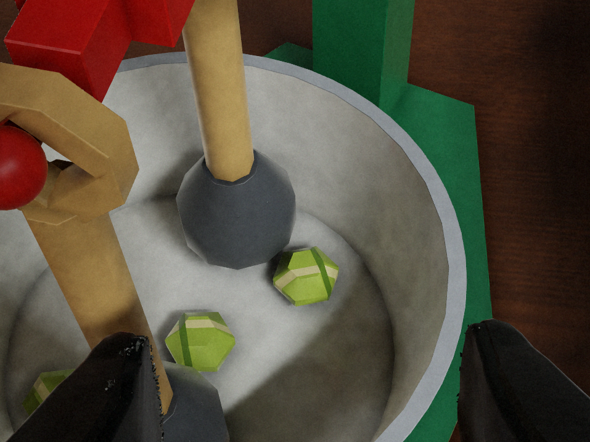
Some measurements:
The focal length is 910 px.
Input: What width must the gripper clear to close on the small green ball seen at [306, 281], in m?
Output: 0.019 m, roughly.
